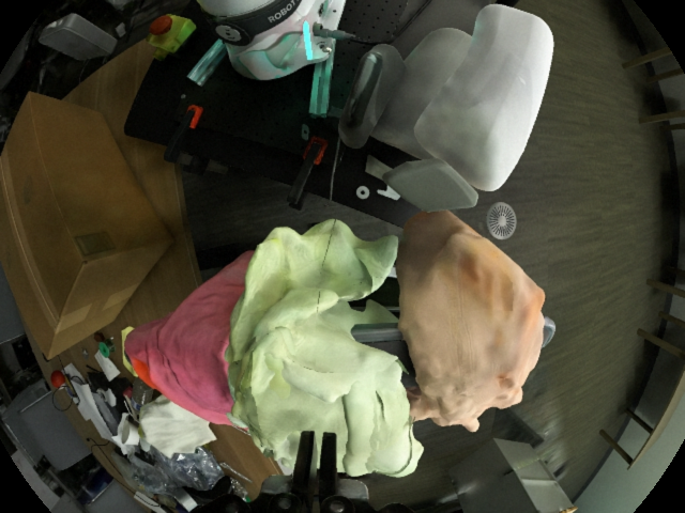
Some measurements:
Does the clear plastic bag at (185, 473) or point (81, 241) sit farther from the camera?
The clear plastic bag at (185, 473)
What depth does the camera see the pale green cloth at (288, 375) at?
11.7 cm
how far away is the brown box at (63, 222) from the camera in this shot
23.9 cm
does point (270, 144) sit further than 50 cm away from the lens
No
